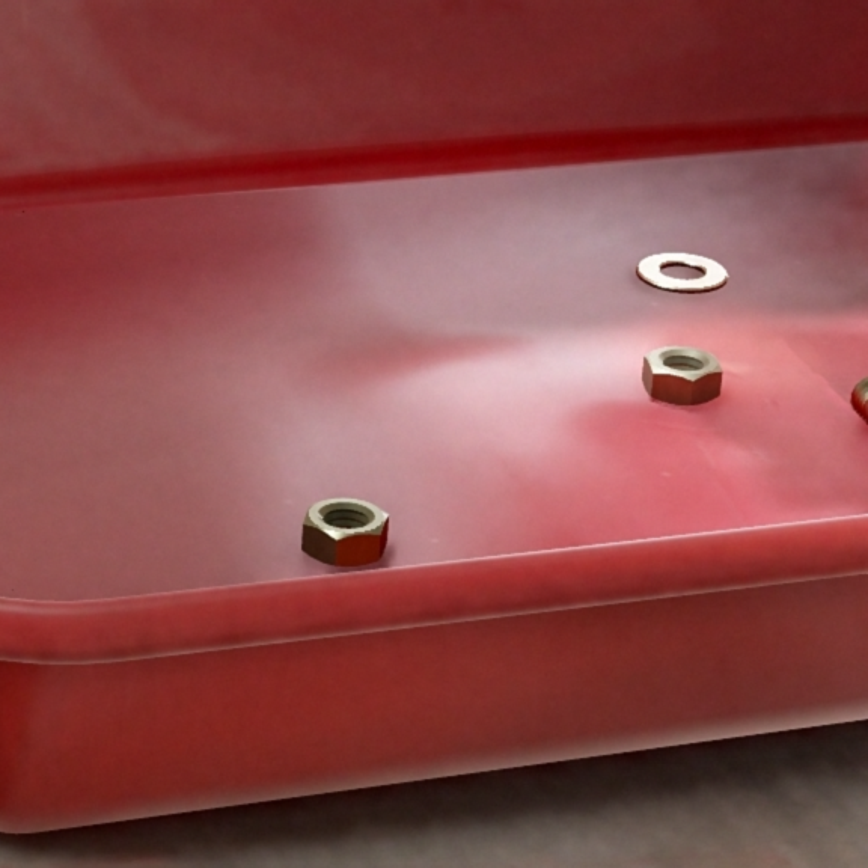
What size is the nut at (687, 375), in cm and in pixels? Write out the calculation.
Physical size ~ 1.4 cm
Edges: (641, 375), (721, 375)
Size in the image = 721 - 641 = 80 px
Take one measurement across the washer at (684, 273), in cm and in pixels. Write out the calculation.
Physical size ~ 1.7 cm
Edges: (635, 273), (727, 273)
Size in the image = 727 - 635 = 92 px
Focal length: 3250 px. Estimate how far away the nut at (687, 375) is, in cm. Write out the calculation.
Depth = focal length * physical size / size in the image = 3250 * 1.4 / 80 = 56.9 cm
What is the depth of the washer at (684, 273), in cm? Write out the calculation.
Depth = focal length * physical size / size in the image = 3250 * 1.7 / 92 = 60.1 cm
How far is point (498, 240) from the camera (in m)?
0.609
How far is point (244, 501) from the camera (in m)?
0.509
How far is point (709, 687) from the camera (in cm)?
44.0
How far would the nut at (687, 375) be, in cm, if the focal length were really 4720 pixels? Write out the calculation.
Depth = focal length * physical size / size in the image = 4720 * 1.4 / 80 = 82.6 cm
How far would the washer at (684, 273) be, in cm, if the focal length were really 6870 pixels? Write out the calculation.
Depth = focal length * physical size / size in the image = 6870 * 1.7 / 92 = 126.9 cm
